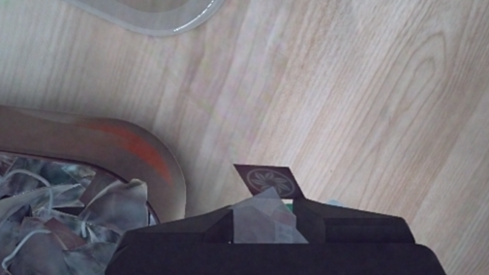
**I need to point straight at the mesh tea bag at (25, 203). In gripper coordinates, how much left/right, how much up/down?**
10.8 centimetres left / 1.8 centimetres down

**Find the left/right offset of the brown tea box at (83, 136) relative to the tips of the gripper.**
8.7 centimetres left

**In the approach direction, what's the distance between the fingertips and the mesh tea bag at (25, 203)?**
4.8 centimetres

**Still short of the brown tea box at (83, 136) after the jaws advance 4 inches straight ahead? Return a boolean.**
false

